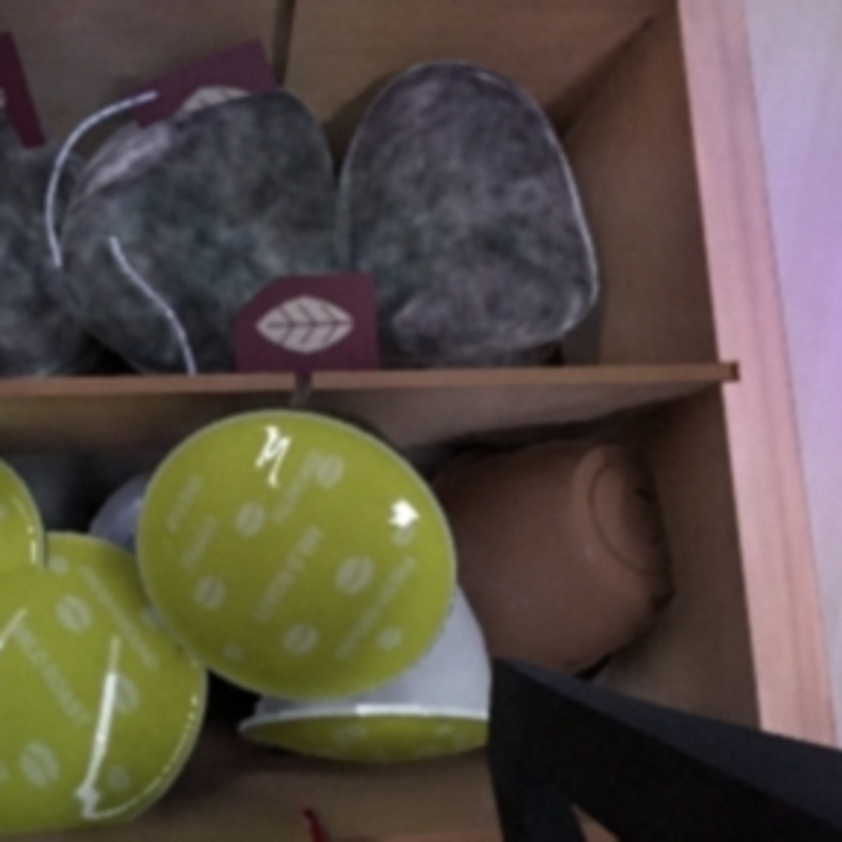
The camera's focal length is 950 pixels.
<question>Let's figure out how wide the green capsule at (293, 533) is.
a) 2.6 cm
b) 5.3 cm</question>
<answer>b)</answer>
